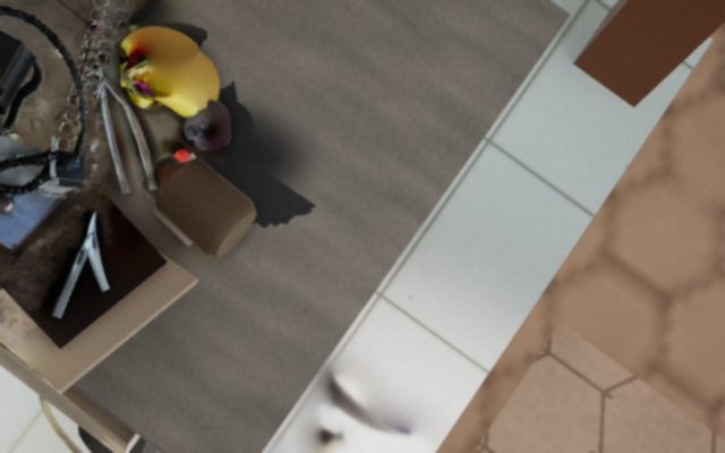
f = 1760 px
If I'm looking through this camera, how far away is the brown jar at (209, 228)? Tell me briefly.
Looks like 1.76 metres.
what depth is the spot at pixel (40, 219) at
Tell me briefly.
1.77 metres from the camera.
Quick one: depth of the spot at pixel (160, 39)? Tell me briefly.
Maybe 1.84 metres.
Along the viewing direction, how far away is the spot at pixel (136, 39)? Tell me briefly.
1.84 metres, roughly.
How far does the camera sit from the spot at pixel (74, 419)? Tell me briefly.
Depth: 1.91 metres.
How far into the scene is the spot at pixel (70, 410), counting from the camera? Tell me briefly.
1.85 metres, roughly.
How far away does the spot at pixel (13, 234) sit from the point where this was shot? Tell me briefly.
Roughly 1.77 metres.
